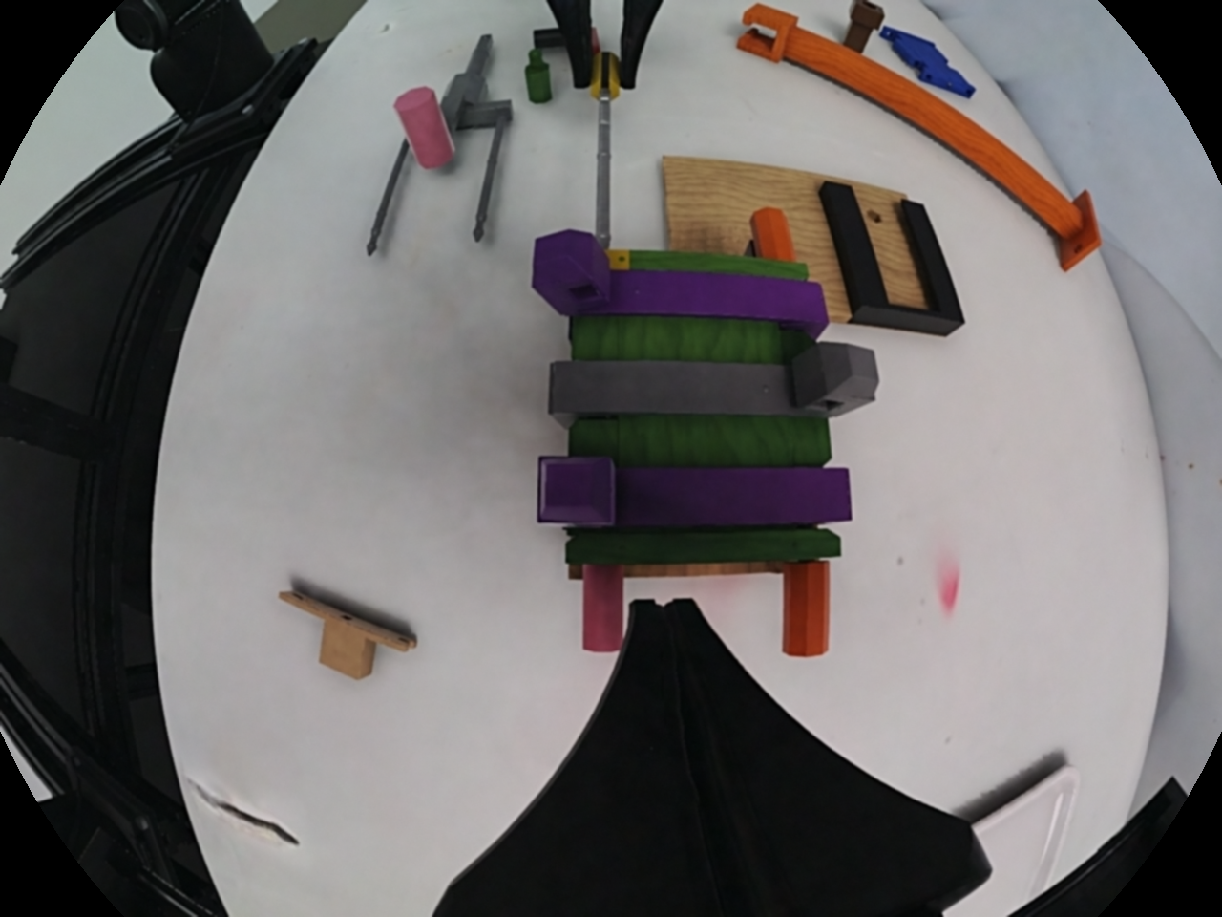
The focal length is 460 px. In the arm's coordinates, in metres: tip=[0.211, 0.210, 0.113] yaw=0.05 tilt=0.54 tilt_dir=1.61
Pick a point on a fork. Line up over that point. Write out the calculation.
Fork: pixel (428, 139)
Going straight down, the gripper lands at: (637, 597)
Offset right in the image ≈ -0.092 m
Offset up in the image ≈ 0.190 m
Image right, in the arm's axes = (cos(yaw), sin(yaw)) = (cos(0.05), sin(0.05)) = (0.999, 0.050)
Image up, in the arm's axes = (-sin(yaw), cos(yaw)) = (-0.050, 0.999)
Move = offset right * image right + offset up * image up = -0.092 * (0.999, 0.050) + 0.190 * (-0.050, 0.999) = (-0.101, 0.185) m
New position = tip + move = (0.211, 0.210) + (-0.101, 0.185) = (0.110, 0.395) m
Length of the move = sqrt((-0.101)^2 + 0.185^2) = 0.211 m
Lined up before moving (within 0.02 m)? 0.211 >= 0.02, so no
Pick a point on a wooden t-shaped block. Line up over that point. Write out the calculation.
Wooden t-shaped block: pixel (344, 639)
Going straight down, the gripper lands at: (637, 597)
Offset right in the image ≈ -0.112 m
Offset up in the image ≈ -0.021 m
Image right, in the arm's axes = (cos(yaw), sin(yaw)) = (cos(0.05), sin(0.05)) = (0.999, 0.050)
Image up, in the arm's axes = (-sin(yaw), cos(yaw)) = (-0.050, 0.999)
Move = offset right * image right + offset up * image up = -0.112 * (0.999, 0.050) + (-0.021) * (-0.050, 0.999) = (-0.111, -0.027) m
New position = tip + move = (0.211, 0.210) + (-0.111, -0.027) = (0.100, 0.183) m
Length of the move = sqrt((-0.111)^2 + (-0.027)^2) = 0.114 m
Lined up before moving (within 0.02 m)? 0.114 >= 0.02, so no
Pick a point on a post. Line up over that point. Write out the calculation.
Post: pixel (895, 91)
Going straight down, the gripper lands at: (637, 597)
Offset right in the image ≈ 0.186 m
Offset up in the image ≈ 0.304 m
Image right, in the arm's axes = (cos(yaw), sin(yaw)) = (cos(0.05), sin(0.05)) = (0.999, 0.050)
Image up, in the arm's axes = (-sin(yaw), cos(yaw)) = (-0.050, 0.999)
Move = offset right * image right + offset up * image up = 0.186 * (0.999, 0.050) + 0.304 * (-0.050, 0.999) = (0.171, 0.313) m
New position = tip + move = (0.211, 0.210) + (0.171, 0.313) = (0.382, 0.523) m
Length of the move = sqrt(0.171^2 + 0.313^2) = 0.357 m
Lined up before moving (within 0.02 m)? 0.357 >= 0.02, so no
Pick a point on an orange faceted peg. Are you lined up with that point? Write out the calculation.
Orange faceted peg: pixel (770, 226)
Going straight down, the gripper lands at: (637, 597)
Offset right in the image ≈ 0.040 m
Offset up in the image ≈ 0.111 m
Image right, in the arm's axes = (cos(yaw), sin(yaw)) = (cos(0.05), sin(0.05)) = (0.999, 0.050)
Image up, in the arm's axes = (-sin(yaw), cos(yaw)) = (-0.050, 0.999)
Move = offset right * image right + offset up * image up = 0.040 * (0.999, 0.050) + 0.111 * (-0.050, 0.999) = (0.034, 0.113) m
New position = tip + move = (0.211, 0.210) + (0.034, 0.113) = (0.245, 0.323) m
Length of the move = sqrt(0.034^2 + 0.113^2) = 0.118 m
Lined up (within 0.02 m)? 0.118 >= 0.02, so no
